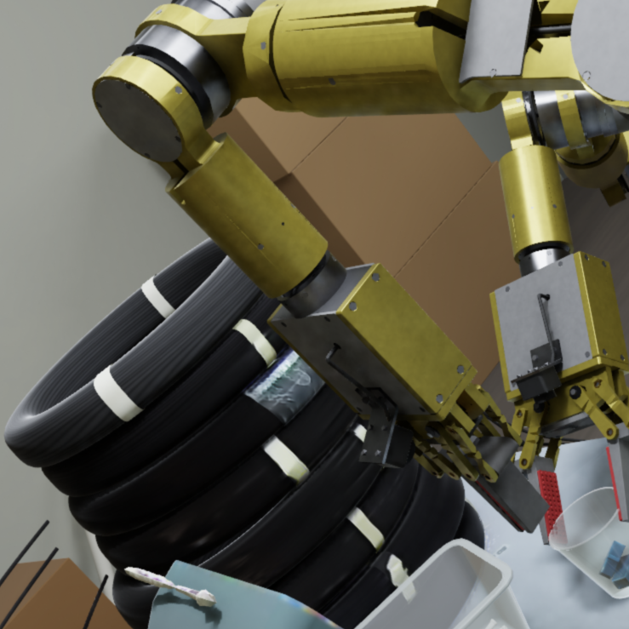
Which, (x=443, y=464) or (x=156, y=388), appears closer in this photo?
(x=443, y=464)

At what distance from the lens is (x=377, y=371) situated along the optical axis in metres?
0.744

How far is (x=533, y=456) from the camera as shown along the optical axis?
3.188ft

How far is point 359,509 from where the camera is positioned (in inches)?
41.47

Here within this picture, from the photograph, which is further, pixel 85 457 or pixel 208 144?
pixel 85 457

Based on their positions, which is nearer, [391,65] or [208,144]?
[391,65]

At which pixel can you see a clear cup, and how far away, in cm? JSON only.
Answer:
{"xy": [613, 568], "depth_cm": 91.5}

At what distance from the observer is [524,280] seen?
39.61 inches

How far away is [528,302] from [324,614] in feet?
0.995

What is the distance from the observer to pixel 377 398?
76.1 cm

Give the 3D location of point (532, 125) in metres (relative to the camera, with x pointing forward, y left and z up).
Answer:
(1.050, -0.179, 0.156)

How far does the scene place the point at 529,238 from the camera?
3.302 ft

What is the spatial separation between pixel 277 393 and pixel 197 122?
0.383 m

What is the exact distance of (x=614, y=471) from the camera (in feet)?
3.010

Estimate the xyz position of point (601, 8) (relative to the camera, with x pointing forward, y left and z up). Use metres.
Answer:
(0.532, -0.119, 0.128)

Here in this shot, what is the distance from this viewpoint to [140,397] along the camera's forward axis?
1.020 metres

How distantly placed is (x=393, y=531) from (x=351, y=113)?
0.523m

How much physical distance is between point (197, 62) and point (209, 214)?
83 mm
